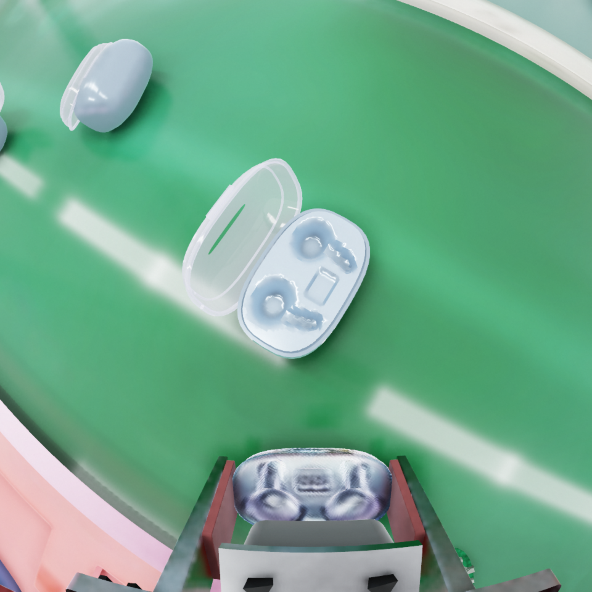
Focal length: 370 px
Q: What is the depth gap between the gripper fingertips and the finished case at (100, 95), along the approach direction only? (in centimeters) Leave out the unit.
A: 6.4
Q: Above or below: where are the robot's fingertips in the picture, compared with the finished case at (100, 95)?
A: below
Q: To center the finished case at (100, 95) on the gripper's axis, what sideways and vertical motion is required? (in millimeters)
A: left: 119 / up: 179
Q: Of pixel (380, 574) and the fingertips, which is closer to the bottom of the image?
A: pixel (380, 574)
